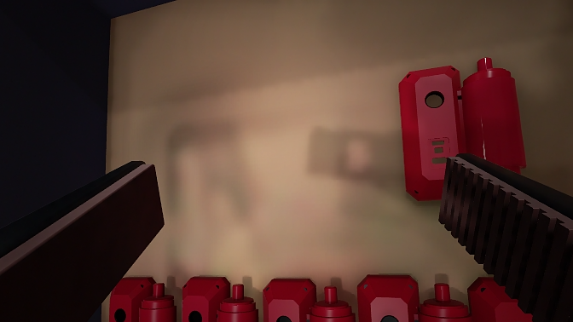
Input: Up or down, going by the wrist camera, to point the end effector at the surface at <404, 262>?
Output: To be aimed dead at the surface at <404, 262>, I should move in my camera view down.
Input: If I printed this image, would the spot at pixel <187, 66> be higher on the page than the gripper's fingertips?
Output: Yes.
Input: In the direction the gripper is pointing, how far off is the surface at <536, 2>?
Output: The along-axis distance from the fingertips to the surface at <536, 2> works out to 15.4 cm.
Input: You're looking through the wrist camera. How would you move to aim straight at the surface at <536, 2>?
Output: The lateral and vertical move bringing the gripper in line with the surface at <536, 2> is 16.4 cm to the right and 7.4 cm up.
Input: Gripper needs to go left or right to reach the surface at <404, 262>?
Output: To center on the surface at <404, 262>, the arm must translate right.
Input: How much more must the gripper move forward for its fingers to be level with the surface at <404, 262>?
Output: The remaining forward travel before the fingers are even with the surface at <404, 262> is 9.8 cm.
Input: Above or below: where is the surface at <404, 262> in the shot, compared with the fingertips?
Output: The surface at <404, 262> appears below the fingertips in the shot.
